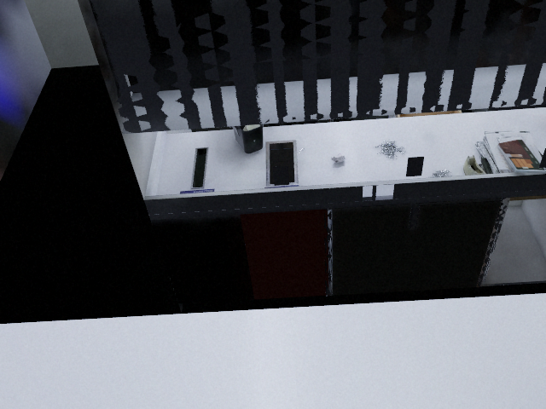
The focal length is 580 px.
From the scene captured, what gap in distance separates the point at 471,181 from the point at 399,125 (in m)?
0.60

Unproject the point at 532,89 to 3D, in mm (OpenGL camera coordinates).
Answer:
(1041, 460, -2342)

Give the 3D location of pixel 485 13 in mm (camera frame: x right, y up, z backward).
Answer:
(763, 689, -2102)

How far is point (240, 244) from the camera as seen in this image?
2998 millimetres

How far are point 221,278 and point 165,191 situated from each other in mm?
597

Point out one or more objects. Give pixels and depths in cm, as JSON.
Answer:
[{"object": "booklet", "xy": [519, 149], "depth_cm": 278.3}]

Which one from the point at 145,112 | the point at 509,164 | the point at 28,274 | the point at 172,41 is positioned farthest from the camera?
the point at 28,274

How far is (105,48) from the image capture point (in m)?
2.32

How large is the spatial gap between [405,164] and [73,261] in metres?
2.21

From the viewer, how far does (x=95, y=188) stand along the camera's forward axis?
4254mm

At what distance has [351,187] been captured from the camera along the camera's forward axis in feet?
8.90

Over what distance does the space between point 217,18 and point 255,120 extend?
0.45m

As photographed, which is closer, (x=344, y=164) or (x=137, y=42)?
(x=137, y=42)

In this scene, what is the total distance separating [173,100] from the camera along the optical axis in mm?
2617

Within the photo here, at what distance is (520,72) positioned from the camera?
2561mm

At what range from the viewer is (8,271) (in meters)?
3.76

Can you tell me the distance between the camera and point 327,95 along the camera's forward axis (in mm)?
2551

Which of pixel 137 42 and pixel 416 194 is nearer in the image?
pixel 137 42
